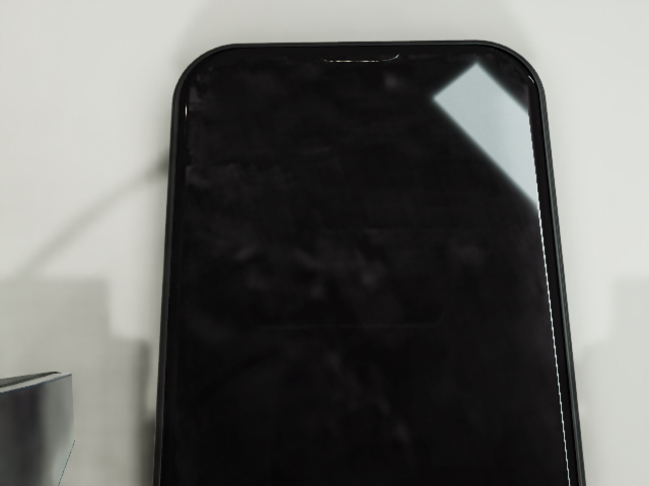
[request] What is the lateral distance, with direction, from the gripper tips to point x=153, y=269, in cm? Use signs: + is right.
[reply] -4.5
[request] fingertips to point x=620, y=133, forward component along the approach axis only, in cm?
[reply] 6.5
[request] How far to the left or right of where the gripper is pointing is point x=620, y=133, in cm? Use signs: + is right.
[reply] 6.1
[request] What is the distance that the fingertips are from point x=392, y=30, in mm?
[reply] 103
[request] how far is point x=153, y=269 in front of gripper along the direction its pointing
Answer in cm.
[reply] 5.3
